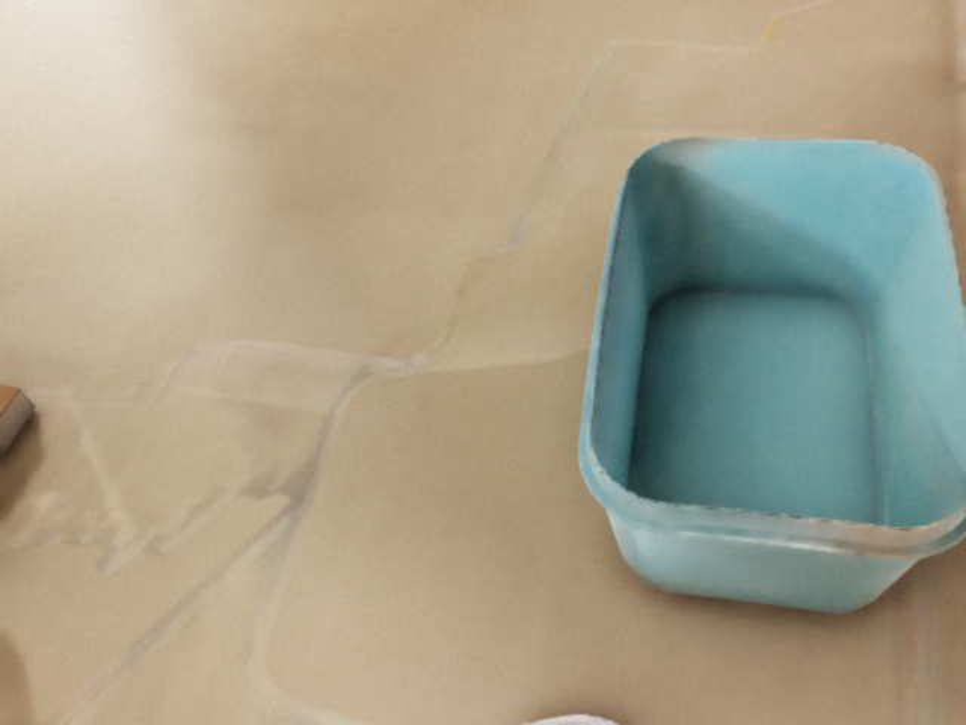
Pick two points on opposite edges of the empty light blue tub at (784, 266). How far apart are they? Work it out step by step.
Physical span ≈ 14.1 cm
Edge pixels: (769, 603), (781, 139)
Apparent span = √((781 - 769)² + (603 - 139)²) = 464 px
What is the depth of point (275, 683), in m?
0.266
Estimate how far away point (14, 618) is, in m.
0.290
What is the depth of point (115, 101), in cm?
45.8
